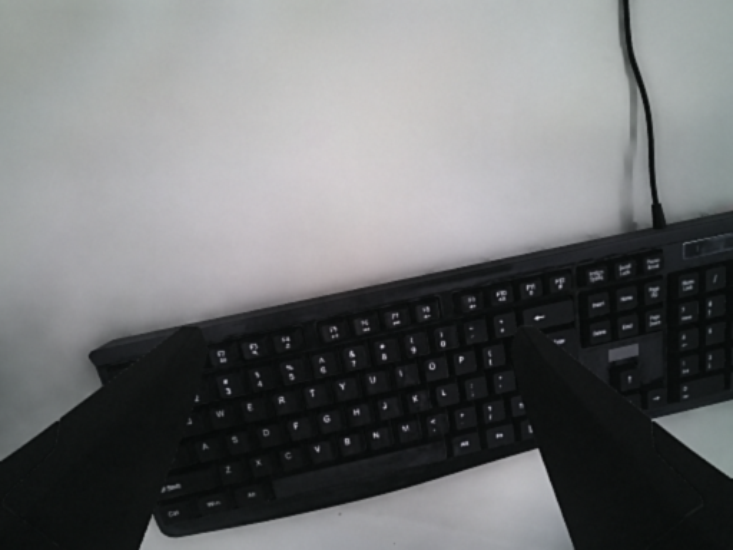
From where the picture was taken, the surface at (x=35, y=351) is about 23.0 centimeters away.
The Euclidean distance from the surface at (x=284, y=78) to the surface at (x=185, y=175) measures 8.4 centimeters.
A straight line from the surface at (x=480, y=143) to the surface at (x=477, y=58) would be 5.1 centimeters long.
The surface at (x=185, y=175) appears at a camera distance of 22.2 centimeters.
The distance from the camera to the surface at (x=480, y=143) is 23.5 centimeters.
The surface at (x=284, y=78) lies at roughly 21.9 centimeters from the camera.
